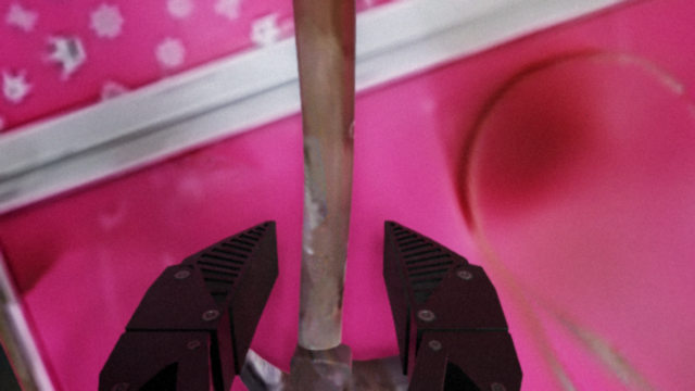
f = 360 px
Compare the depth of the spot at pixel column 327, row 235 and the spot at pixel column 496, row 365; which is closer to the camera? spot at pixel column 496, row 365
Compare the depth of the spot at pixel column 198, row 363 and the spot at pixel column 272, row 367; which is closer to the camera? spot at pixel column 198, row 363
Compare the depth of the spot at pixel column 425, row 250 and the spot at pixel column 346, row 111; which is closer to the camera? spot at pixel column 425, row 250
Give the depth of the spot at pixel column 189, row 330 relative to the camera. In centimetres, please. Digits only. 9.4
